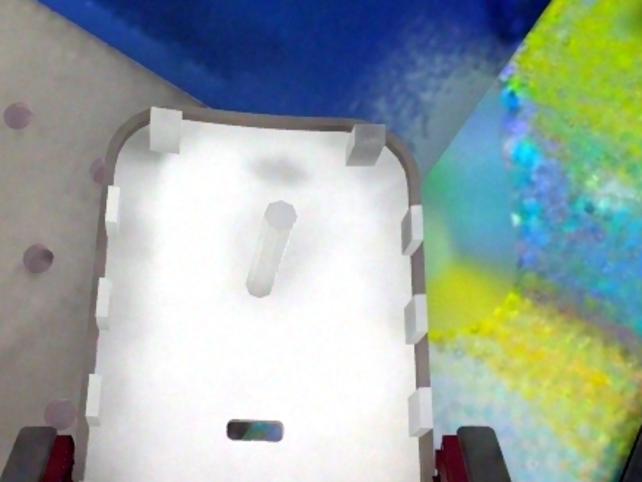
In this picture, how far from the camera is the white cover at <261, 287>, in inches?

About 5.5in.

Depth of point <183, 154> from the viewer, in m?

Around 0.152m.

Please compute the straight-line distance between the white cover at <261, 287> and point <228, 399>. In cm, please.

About 1.8cm.

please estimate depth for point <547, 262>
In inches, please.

Roughly 7.6in.

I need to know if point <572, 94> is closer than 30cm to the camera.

yes

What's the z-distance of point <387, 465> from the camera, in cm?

The depth is 13.6cm.

